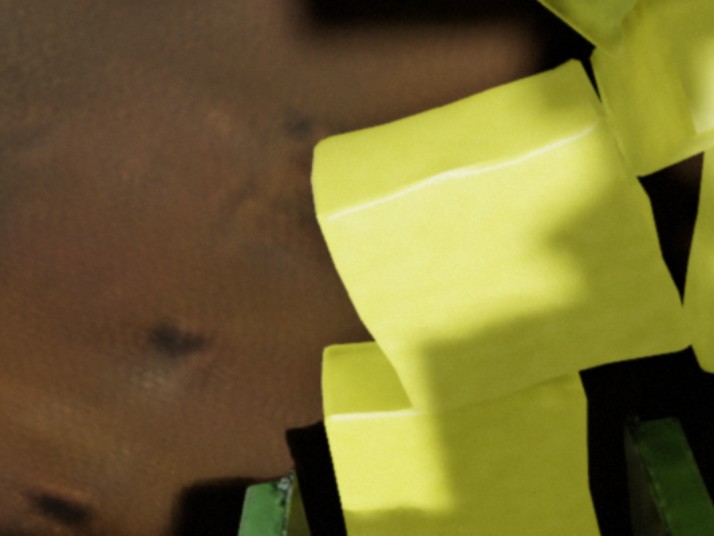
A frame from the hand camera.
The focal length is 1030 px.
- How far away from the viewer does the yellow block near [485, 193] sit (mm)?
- About 131 mm.
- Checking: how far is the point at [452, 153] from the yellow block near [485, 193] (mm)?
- About 7 mm.
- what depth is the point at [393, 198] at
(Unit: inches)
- About 5 in.
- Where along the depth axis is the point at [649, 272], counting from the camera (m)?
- About 0.14 m.
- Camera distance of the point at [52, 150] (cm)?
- About 15 cm.
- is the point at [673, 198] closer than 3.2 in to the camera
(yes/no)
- No.
